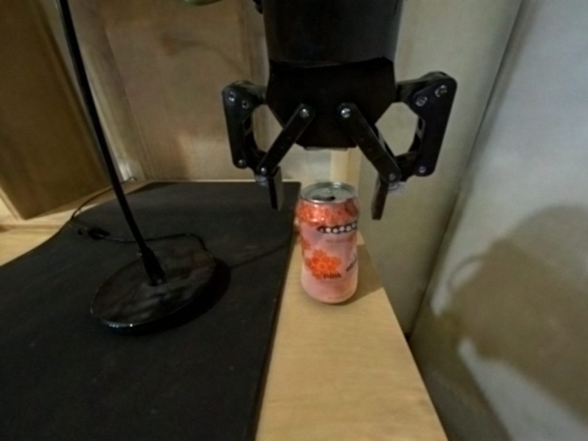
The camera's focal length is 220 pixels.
i need the depth for the spot at pixel (x=159, y=332)
Reply in plain English. -> From the lens, the spot at pixel (x=159, y=332) is about 209 millimeters away.
What is the depth value of the black desk lamp at (x=166, y=277)? Reply in plain English. -> The z-distance from the camera to the black desk lamp at (x=166, y=277) is 248 millimeters.
Report the depth value at the spot at pixel (x=26, y=201). Reply in plain English. -> The distance between the lens and the spot at pixel (x=26, y=201) is 406 millimeters.
Measure the black desk lamp at (x=166, y=277) to the spot at pixel (x=518, y=422), straight line. Reply in plain English. -> The black desk lamp at (x=166, y=277) and the spot at pixel (x=518, y=422) are 704 millimeters apart.
From this vantage point, how far off is the spot at pixel (x=559, y=9)? Reply in plain English. -> The z-distance from the camera to the spot at pixel (x=559, y=9) is 367 millimeters.
Taking 200 millimeters as the threshold, is the spot at pixel (x=518, y=422) beyond it from the camera? Return a boolean. -> True
